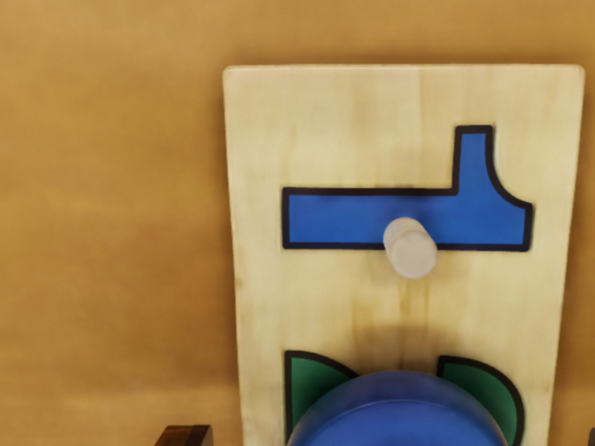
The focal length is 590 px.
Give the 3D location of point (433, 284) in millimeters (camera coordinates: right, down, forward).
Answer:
(22, 10, 94)

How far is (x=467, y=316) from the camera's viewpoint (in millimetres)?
94

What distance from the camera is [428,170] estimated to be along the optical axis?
3.55 inches

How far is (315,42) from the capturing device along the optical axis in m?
0.100

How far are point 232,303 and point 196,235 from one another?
0.014 m

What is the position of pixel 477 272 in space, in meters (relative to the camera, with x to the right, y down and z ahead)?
(0.029, 0.008, 0.093)

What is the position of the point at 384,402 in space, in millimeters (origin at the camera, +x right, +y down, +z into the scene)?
(13, 27, 87)

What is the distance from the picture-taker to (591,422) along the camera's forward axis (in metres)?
0.109

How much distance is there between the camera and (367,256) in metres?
0.094

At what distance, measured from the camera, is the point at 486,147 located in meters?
0.089

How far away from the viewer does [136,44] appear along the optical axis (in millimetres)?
102

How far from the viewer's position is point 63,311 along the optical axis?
0.370 ft

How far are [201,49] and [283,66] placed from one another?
19mm

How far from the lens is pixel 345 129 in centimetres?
9.0

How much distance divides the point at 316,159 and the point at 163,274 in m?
0.038

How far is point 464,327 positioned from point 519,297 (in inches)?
0.40

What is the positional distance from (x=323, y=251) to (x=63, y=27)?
0.056 m
